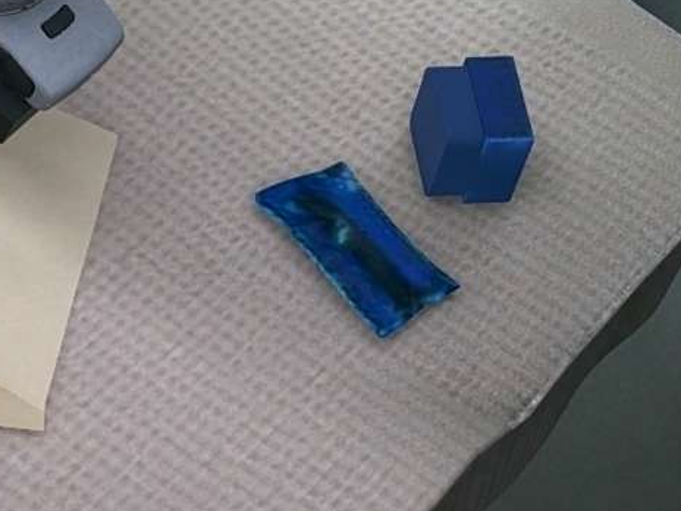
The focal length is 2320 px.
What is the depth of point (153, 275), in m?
1.350
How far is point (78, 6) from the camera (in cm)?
121.0
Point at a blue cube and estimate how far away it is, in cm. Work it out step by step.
Location: (457, 104)
Edges: (457, 66), (487, 202)
Size in the image = √((487 − 457)² + (202 − 66)²) = 139 px
True size ≈ 8.7 cm
Depth = focal length × true size ÷ size in the image = 2320 × 8.7 ÷ 139 = 145.2 cm
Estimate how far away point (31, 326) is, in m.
1.312
